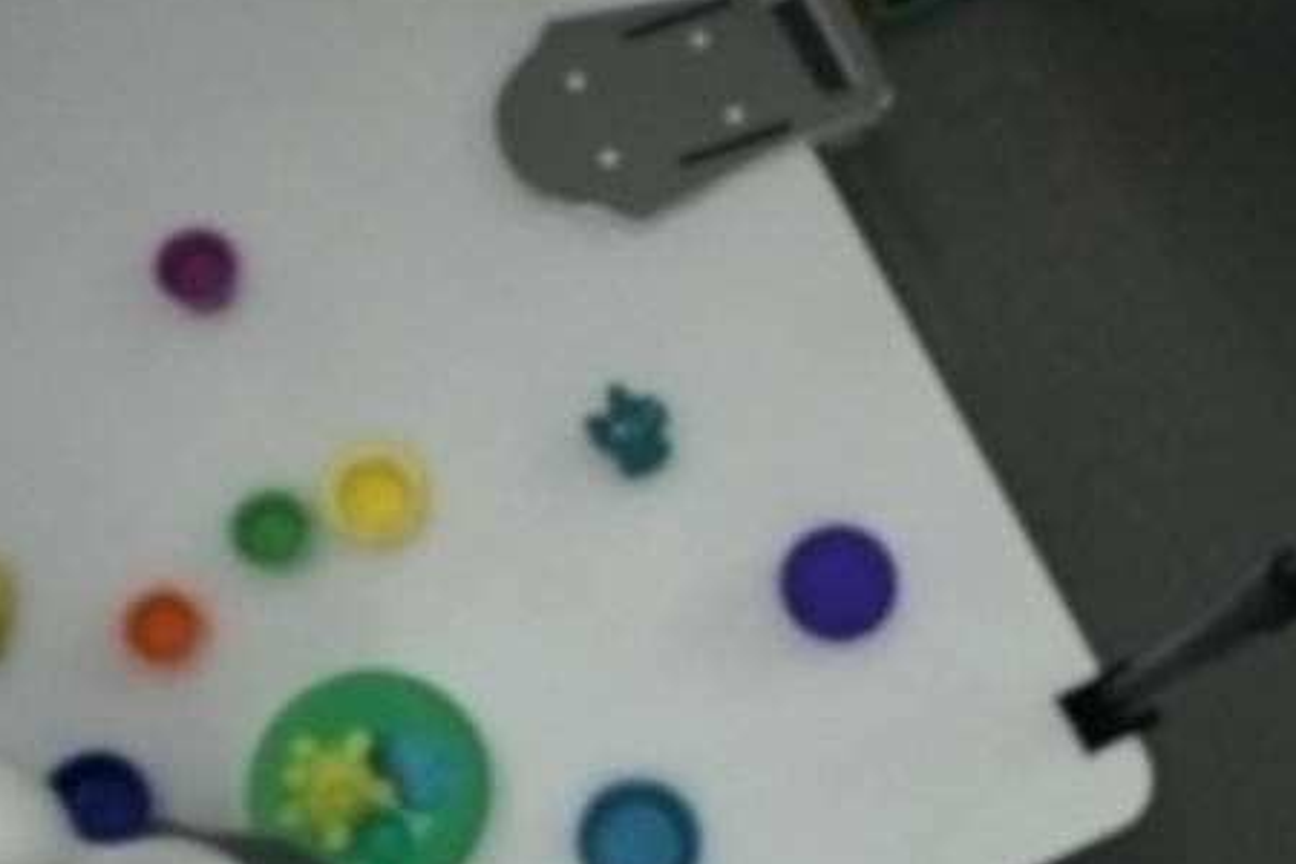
Q1. Whats the length of the grey plate located at 597,116
A1. approx. 294 mm

Q2. Width of the yellow cup located at 381,505 greater than 140 mm? True or false?
A2. false

Q3. How far off is the grey plate located at 597,116 from whoever took this picture?
A3. approx. 1253 mm

Q4. Find the distance between the grey plate located at 597,116 and the yellow cup located at 381,505.
A4. approx. 335 mm

Q5. Estimate the camera's range to the small green cup located at 257,519.
A5. approx. 1176 mm

Q6. please estimate depth for the yellow cup located at 381,505
A6. approx. 1182 mm

